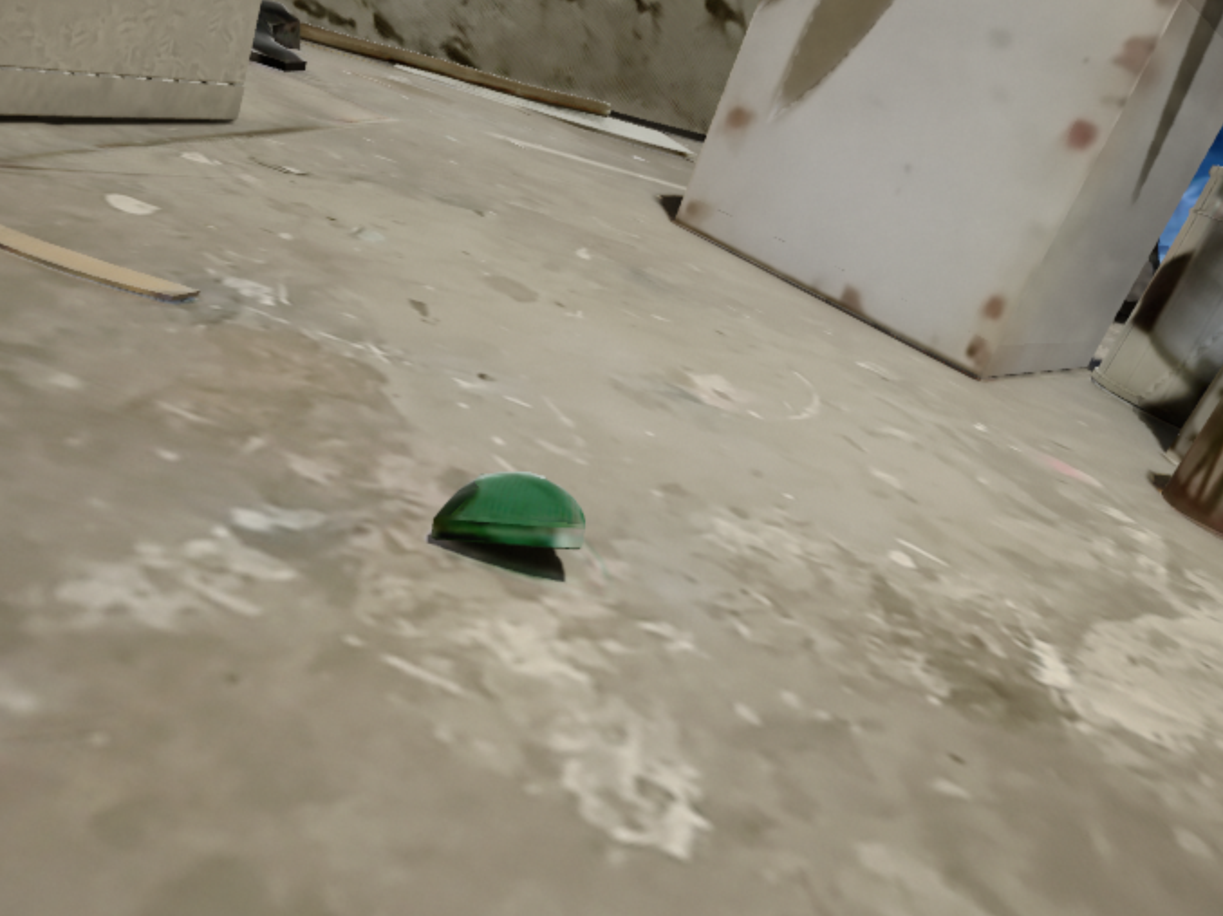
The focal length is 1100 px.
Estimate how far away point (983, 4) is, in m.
0.800
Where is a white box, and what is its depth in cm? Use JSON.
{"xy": [855, 163], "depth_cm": 87.6}
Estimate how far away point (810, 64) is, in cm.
89.2
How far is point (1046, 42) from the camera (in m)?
0.774
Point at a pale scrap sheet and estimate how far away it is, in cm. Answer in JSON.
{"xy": [609, 123], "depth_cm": 146.3}
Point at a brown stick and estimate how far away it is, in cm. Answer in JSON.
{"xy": [537, 96], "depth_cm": 138.9}
